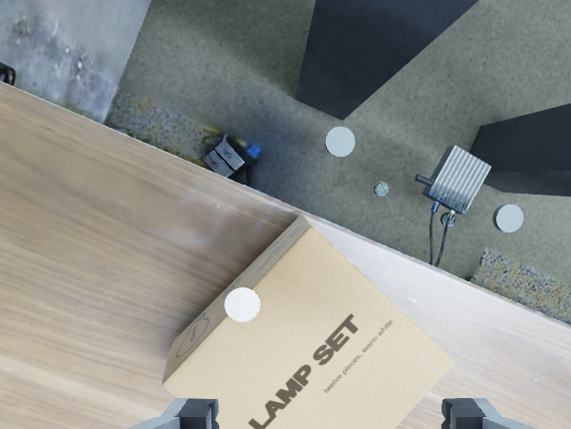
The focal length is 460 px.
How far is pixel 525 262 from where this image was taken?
1296 mm

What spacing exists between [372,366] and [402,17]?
0.369 meters

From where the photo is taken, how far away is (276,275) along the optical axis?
32.1cm

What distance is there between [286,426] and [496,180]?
1003mm

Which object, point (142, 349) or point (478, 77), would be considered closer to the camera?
point (142, 349)

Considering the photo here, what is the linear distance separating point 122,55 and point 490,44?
3.153ft

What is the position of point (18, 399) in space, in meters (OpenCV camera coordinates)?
(-0.231, 0.161, 0.415)

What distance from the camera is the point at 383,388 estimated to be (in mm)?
329

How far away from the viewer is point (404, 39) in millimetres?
554

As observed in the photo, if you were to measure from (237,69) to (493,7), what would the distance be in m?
0.708

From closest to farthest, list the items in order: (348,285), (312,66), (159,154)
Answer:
(348,285)
(159,154)
(312,66)

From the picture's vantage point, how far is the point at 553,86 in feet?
4.130

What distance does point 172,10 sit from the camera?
1.231 metres

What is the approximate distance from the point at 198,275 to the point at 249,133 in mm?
889

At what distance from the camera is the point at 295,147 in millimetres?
1261

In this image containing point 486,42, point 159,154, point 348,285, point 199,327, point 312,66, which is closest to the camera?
point 348,285

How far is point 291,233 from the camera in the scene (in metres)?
0.357

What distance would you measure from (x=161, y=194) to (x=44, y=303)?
13.7 centimetres

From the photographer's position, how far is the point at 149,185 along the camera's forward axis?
1.322 feet

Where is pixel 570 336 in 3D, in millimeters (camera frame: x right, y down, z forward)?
(272, 117, 420)

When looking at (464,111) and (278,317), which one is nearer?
(278,317)

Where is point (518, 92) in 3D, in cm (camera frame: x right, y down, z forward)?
(64.7, -33.8, 125.9)

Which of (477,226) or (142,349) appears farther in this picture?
(477,226)
